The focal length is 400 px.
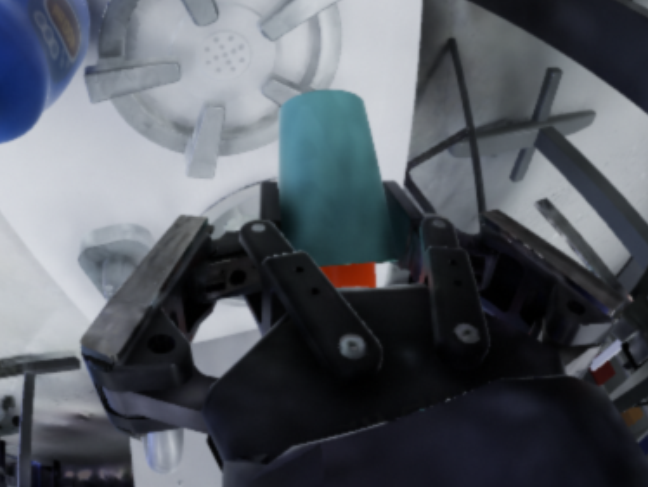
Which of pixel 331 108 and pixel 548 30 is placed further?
pixel 548 30

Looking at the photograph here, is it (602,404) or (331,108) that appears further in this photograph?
(331,108)

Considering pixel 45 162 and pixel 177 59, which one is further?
pixel 45 162

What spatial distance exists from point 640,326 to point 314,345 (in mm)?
296

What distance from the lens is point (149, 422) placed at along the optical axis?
0.265 feet

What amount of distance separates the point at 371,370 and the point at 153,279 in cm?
5.4

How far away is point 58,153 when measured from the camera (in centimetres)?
19.7

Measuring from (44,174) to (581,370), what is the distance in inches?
11.12

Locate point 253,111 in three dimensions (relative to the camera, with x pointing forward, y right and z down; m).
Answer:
(0.223, -0.040, -0.077)

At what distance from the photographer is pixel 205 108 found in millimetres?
189

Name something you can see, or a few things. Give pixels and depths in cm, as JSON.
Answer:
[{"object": "chair", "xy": [0, 413], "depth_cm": 126.8}, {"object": "teal cup", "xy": [319, 215], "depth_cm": 13.8}, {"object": "blue detergent bottle", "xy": [28, 63], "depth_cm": 8.2}]

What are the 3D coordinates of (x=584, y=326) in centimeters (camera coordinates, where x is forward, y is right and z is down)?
(9.0, 6.9, 2.4)

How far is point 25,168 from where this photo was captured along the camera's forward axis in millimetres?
195

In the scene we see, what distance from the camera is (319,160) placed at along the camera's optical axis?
141 millimetres

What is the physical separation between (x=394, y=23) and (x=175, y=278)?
0.650 ft

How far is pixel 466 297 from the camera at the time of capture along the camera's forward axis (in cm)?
9.3

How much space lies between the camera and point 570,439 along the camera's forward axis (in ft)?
0.13

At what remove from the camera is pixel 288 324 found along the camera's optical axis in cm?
9.1
